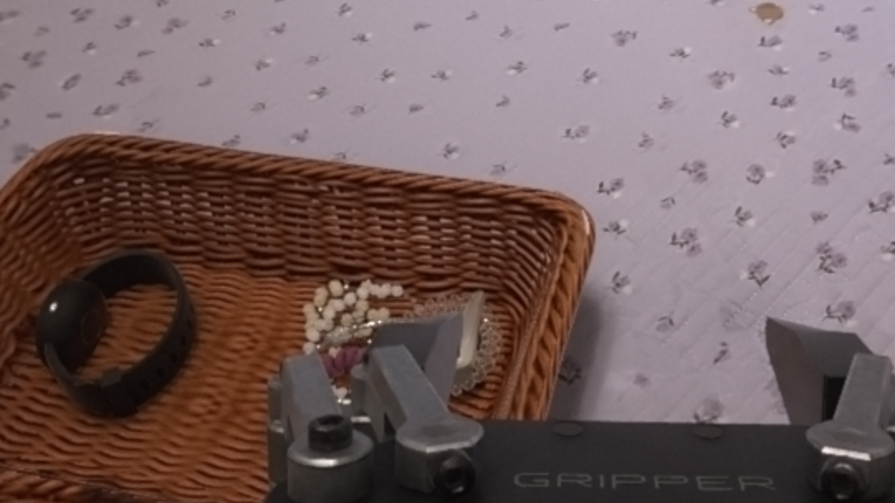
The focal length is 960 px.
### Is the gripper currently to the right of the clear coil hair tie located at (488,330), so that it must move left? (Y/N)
Y

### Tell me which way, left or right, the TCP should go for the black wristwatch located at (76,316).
The black wristwatch located at (76,316) lies to the gripper's left.

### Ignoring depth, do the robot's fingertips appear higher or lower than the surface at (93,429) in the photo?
In the photo, the robot's fingertips appear higher than the surface at (93,429).

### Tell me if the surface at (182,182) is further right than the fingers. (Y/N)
N

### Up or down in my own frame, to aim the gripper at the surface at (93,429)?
For pointing at the surface at (93,429), the required vertical shift in the tool frame is down.

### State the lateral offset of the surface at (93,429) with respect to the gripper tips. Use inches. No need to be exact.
Measured left/right from the fingertips, the surface at (93,429) sits 9 inches to the left.

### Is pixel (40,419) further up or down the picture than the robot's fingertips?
In the picture, pixel (40,419) appears further down.

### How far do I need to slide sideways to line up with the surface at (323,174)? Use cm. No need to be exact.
With respect to the gripper tips, the lateral displacement of the surface at (323,174) is 13 centimetres to the left.

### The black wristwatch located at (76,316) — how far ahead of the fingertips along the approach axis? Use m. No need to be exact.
In the pointing direction, the distance still to close between the jaws and the black wristwatch located at (76,316) is 0.21 metres.

